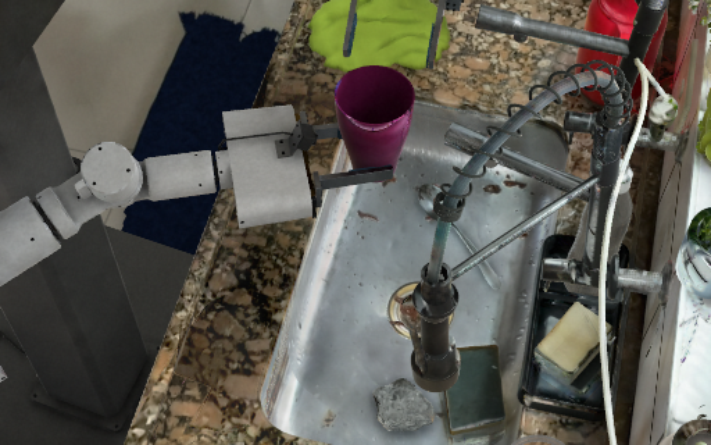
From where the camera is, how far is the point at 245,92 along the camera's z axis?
2705 millimetres

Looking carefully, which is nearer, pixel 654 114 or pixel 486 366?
pixel 654 114

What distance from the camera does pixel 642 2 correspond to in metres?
1.154

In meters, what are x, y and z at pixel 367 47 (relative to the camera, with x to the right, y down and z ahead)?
(0.017, -0.252, 1.632)

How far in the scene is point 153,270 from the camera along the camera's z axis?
6.930ft

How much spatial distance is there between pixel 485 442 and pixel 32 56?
29.12 inches

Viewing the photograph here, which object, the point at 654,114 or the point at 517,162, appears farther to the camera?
the point at 654,114

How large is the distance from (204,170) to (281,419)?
0.355 metres

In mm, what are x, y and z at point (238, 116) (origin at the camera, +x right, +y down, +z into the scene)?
(-144, -130, 1382)

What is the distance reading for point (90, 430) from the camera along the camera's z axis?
1.939 m

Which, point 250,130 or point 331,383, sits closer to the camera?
point 250,130

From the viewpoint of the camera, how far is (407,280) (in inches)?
62.93

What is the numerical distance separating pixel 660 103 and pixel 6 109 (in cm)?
74.8

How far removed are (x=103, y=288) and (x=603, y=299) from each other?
908 mm

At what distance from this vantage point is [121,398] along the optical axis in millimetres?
1937

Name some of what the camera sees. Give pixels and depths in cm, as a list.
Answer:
- green scouring sponge (477, 376): 149.0 cm
- pale yellow soap bar (574, 351): 135.1 cm
- purple cup (365, 93): 136.2 cm
- black sink faucet (667, 107): 127.3 cm

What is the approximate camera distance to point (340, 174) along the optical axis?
1348 millimetres

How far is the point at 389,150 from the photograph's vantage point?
1.326 meters
